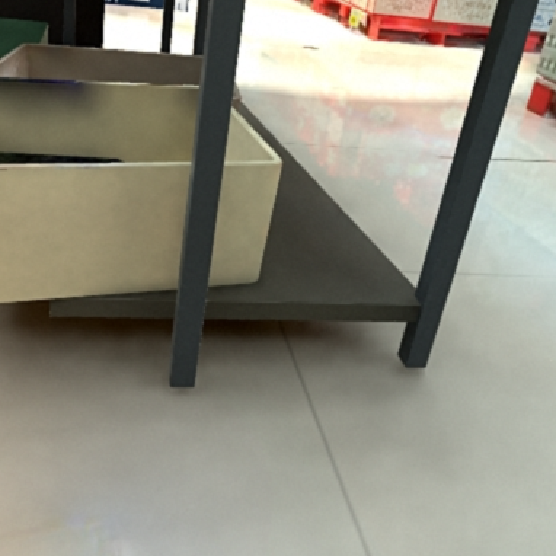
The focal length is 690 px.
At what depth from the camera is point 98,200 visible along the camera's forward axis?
36.20 inches

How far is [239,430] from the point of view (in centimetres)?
100.8

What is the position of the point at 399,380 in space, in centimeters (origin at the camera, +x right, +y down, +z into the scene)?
(19.5, 16.6, 117.8)

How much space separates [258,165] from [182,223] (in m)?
0.139

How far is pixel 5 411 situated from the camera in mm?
954

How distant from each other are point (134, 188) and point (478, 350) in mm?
710

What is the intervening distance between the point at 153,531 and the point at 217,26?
59.9 cm

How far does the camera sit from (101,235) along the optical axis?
95.1 cm

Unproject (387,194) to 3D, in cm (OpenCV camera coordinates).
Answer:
(29.4, -23.2, 191.0)

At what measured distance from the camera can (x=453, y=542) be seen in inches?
35.65

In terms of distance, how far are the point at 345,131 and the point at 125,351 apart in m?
1.475

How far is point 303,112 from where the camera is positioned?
8.203 feet

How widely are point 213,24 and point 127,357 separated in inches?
21.95

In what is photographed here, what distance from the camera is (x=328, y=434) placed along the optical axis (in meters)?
1.034

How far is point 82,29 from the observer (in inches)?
94.95

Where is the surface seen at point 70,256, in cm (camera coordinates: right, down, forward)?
(-29.3, -3.0, 95.0)

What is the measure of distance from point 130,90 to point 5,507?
77.8cm

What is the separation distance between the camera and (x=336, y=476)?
3.164 feet
